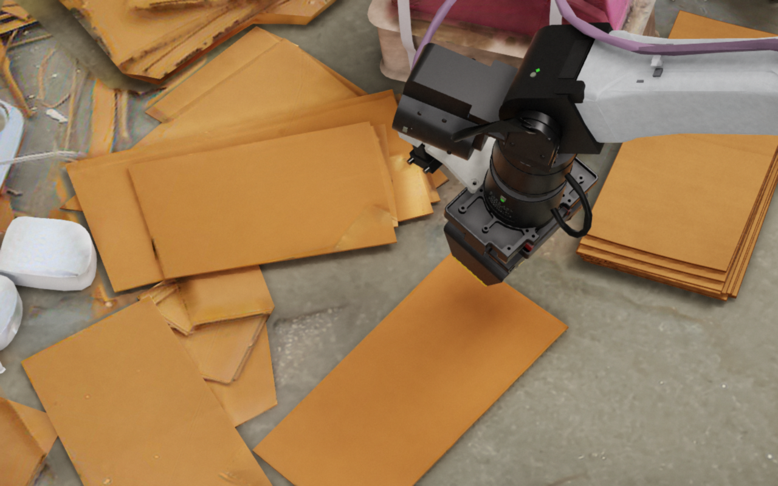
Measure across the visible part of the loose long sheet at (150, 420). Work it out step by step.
Physical span: about 12.1 cm
Edges: (71, 461), (210, 390)
Span in the image = sqrt((210 - 71)^2 + (461 - 390)^2) = 156 px
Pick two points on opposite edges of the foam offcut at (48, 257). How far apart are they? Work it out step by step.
Physical span: about 6.0 cm
Edges: (45, 289), (52, 218)
Span in the image = sqrt((52 - 45)^2 + (289 - 218)^2) = 71 px
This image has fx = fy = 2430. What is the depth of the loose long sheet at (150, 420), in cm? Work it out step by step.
Distance = focal length * physical span / span in the image = 2430 * 12.1 / 156 = 188.5 cm
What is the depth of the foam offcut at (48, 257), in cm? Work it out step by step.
Distance = focal length * physical span / span in the image = 2430 * 6.0 / 71 = 205.4 cm
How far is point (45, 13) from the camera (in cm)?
215.9
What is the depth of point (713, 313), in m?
1.899
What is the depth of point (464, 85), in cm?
166.7
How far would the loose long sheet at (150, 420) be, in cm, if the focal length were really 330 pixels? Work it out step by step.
Distance = focal length * physical span / span in the image = 330 * 12.1 / 156 = 25.6 cm
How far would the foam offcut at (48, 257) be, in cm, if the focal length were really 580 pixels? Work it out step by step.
Distance = focal length * physical span / span in the image = 580 * 6.0 / 71 = 49.0 cm
